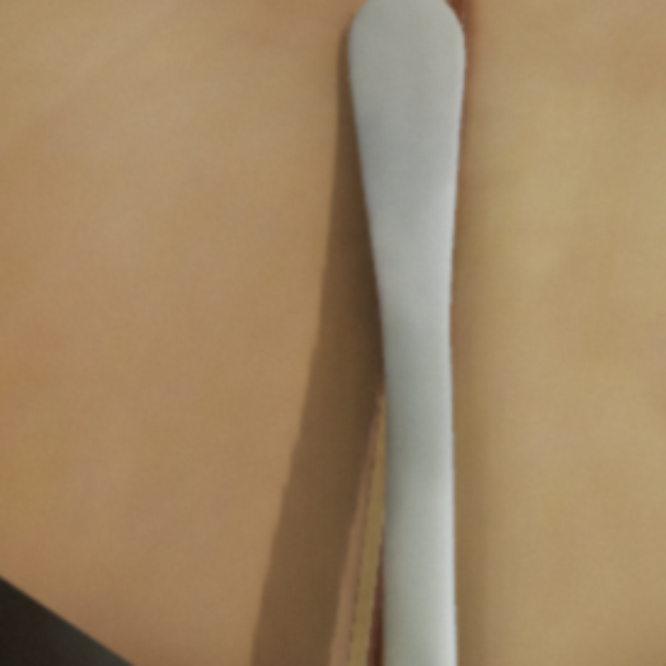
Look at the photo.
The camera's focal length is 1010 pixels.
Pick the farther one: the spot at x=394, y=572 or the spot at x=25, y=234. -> spot at x=25, y=234
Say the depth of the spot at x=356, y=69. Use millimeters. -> 118
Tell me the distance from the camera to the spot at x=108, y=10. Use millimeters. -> 128
